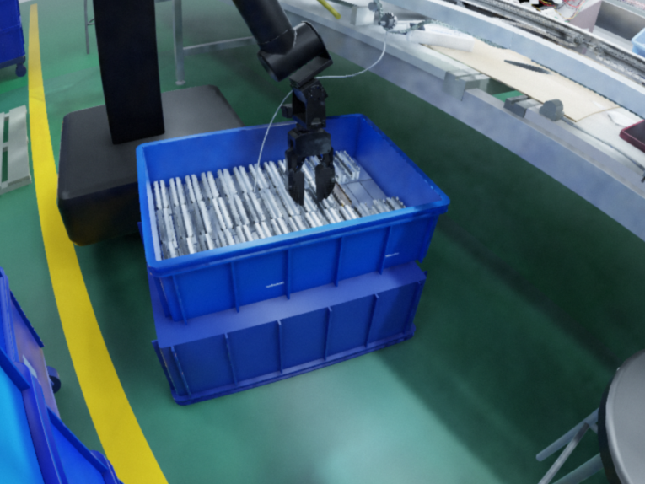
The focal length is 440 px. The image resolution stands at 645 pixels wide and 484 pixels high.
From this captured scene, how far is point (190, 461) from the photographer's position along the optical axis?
0.796 metres

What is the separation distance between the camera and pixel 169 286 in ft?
2.434

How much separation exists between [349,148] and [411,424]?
742mm

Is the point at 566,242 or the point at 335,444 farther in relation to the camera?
the point at 566,242

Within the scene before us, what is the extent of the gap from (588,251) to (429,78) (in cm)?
100.7

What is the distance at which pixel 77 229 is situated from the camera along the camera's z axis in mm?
1039

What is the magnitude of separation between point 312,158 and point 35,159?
1.270 m

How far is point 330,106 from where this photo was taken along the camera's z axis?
2.044 m

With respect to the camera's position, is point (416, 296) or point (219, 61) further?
point (219, 61)

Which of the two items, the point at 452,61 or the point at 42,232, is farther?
the point at 42,232

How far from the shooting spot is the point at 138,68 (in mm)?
1056

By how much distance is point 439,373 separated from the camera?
994mm

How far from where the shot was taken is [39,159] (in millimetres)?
1570

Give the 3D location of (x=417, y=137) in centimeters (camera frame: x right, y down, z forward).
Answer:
(42.0, -46.7, 187.7)

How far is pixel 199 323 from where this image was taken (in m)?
0.812

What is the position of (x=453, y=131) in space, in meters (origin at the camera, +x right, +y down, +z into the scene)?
(0.613, -0.523, 1.958)

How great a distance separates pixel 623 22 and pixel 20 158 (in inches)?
89.69
